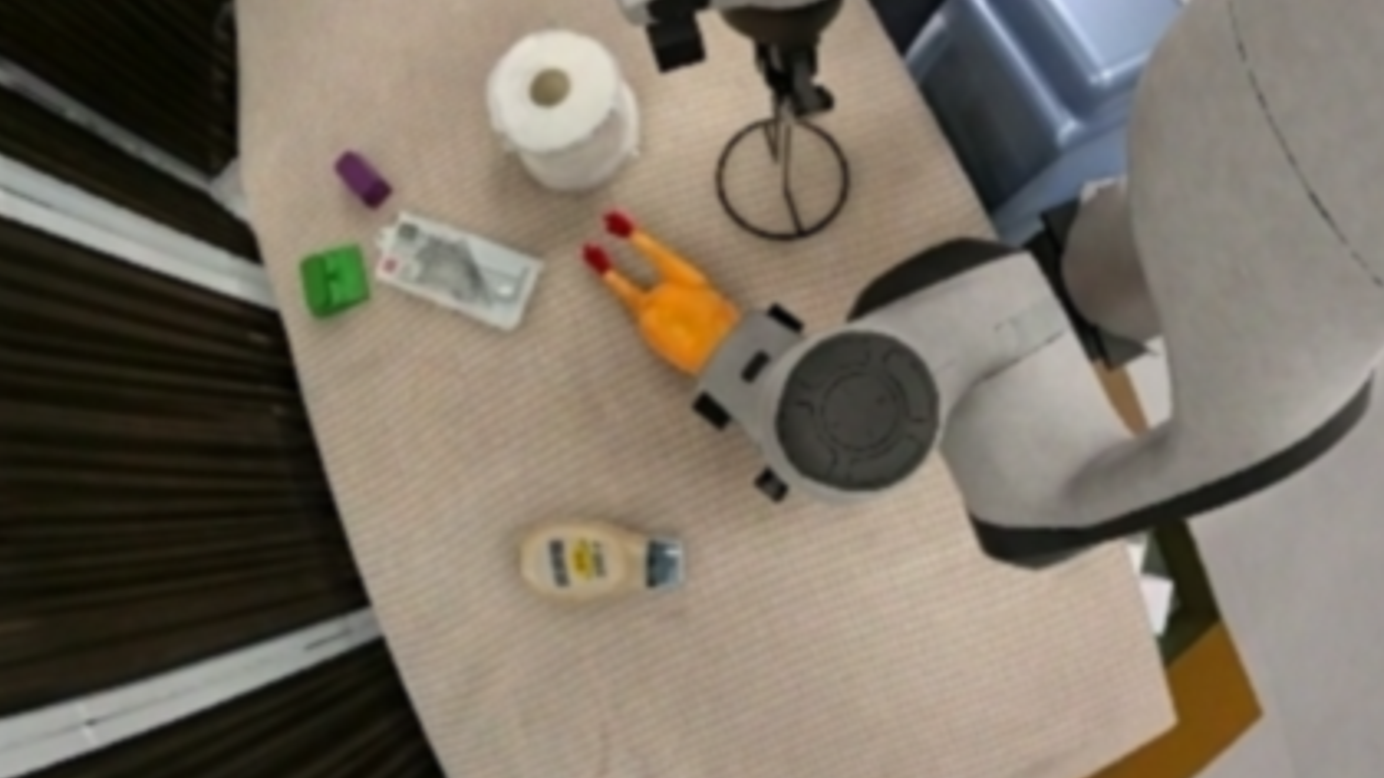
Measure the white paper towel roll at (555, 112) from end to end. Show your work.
True size: about 11.9 cm
Edges: (504, 138), (622, 79)
Size in pixels = sqrt((622 - 504)^2 + (138 - 79)^2) = 132 px
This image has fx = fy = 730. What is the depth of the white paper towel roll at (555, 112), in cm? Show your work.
Depth = focal length * true size / size in pixels = 730 * 11.9 / 132 = 65.8 cm
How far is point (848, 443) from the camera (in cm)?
29.8
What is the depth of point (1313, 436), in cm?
16.1
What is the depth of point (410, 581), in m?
0.667
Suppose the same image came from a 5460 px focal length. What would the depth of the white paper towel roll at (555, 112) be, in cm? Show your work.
Depth = focal length * true size / size in pixels = 5460 * 11.9 / 132 = 492.2 cm
